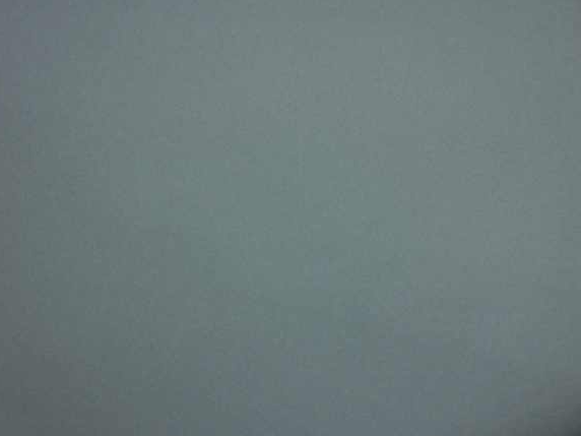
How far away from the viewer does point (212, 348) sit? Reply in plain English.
Maybe 1160 millimetres.

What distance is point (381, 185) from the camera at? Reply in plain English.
Roughly 1190 millimetres from the viewpoint.

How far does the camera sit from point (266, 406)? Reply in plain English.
Its depth is about 1146 millimetres.

